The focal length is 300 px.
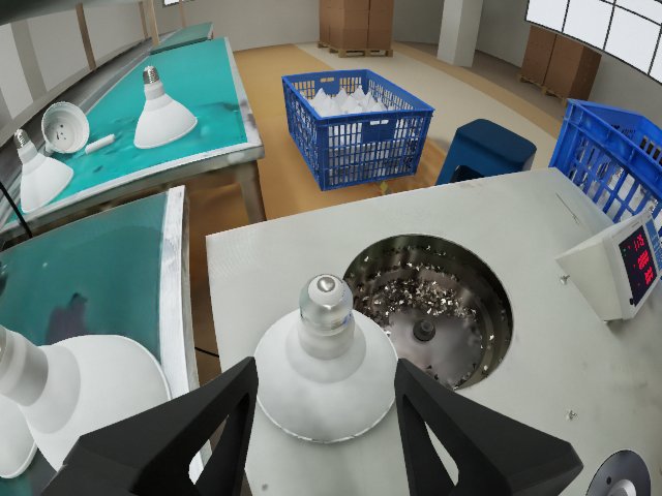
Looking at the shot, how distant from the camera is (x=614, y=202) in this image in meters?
0.48

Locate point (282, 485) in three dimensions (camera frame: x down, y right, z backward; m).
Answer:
(0.169, -0.034, -0.165)

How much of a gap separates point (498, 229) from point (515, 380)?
0.20 metres

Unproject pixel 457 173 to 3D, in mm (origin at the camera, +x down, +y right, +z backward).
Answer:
(-370, 625, -1359)

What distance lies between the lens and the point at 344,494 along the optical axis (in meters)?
0.16

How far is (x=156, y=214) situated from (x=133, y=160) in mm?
196

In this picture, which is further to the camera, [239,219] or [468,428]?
[239,219]

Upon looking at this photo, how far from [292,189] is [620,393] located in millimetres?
1535

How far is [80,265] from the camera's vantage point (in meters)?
0.22

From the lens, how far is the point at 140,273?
0.22 meters

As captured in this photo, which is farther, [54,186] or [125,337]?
[54,186]

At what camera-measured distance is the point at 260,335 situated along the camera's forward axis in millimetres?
248

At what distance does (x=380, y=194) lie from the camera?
1.53m

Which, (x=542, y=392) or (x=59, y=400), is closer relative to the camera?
(x=59, y=400)

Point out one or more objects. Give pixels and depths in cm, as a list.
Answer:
- white bulb [335,374]: 17.0 cm
- white digital display box [631,252]: 22.9 cm

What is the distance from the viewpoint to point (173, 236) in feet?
0.80

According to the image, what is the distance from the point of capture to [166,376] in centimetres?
16.0

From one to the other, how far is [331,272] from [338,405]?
0.14 metres
